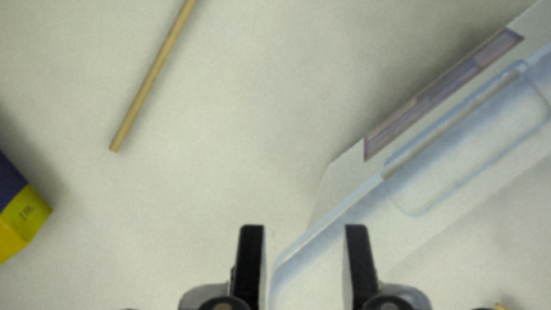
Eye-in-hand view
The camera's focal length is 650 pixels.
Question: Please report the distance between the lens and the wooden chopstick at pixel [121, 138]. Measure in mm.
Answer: ~358 mm

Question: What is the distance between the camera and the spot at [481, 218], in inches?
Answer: ~9.1 in

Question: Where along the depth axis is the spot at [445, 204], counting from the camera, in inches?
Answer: ~8.9 in

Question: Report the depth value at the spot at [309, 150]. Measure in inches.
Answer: ~14.2 in

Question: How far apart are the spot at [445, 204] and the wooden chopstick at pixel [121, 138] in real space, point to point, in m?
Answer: ~0.197 m

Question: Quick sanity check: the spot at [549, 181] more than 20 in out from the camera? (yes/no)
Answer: no

